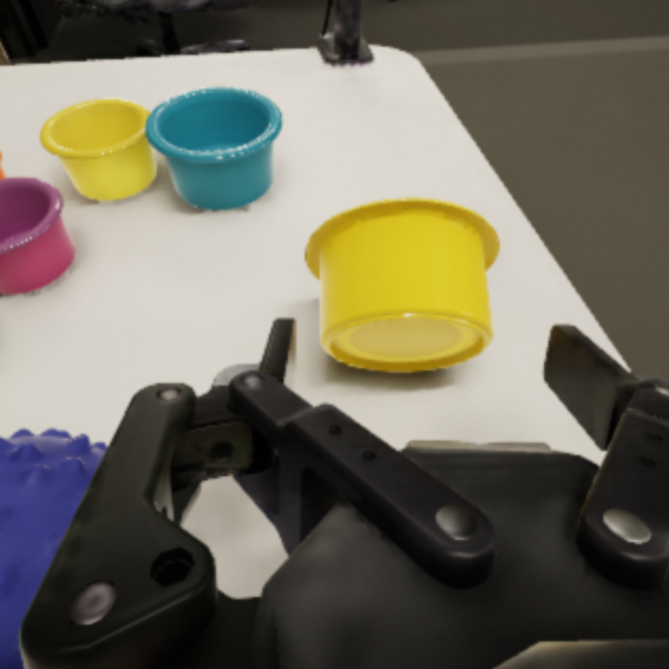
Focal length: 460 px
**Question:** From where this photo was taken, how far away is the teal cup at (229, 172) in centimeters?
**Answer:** Its depth is about 26 centimeters.

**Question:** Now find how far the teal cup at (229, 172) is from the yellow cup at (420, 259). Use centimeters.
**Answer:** I get 14 centimeters.

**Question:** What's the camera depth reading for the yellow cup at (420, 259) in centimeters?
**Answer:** The camera is 17 centimeters from the yellow cup at (420, 259).

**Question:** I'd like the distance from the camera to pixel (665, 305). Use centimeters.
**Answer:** 104 centimeters or so.

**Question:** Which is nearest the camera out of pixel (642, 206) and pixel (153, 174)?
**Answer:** The nearer one is pixel (153, 174).

